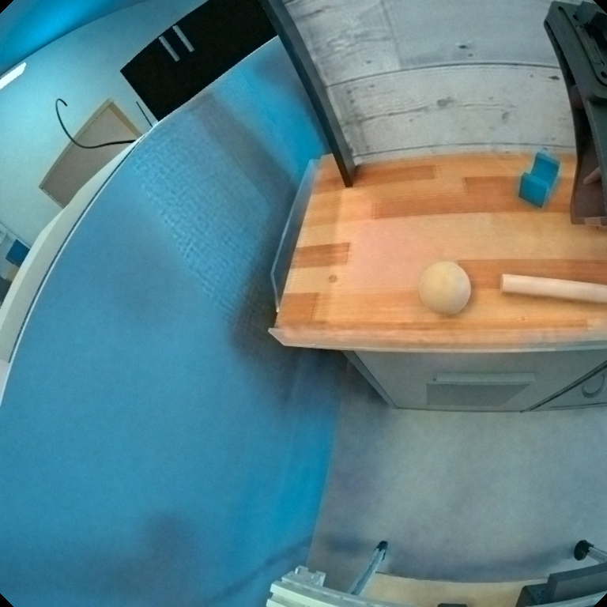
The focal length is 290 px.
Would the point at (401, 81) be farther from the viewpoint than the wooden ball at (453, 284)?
Yes

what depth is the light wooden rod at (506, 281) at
Approx. 189 mm

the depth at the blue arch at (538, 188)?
Approx. 201 mm

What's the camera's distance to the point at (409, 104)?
Approx. 257 mm

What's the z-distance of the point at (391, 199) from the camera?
Approx. 300 mm

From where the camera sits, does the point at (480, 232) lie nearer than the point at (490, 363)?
Yes

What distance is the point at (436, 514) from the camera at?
Approx. 506 mm

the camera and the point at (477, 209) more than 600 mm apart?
No

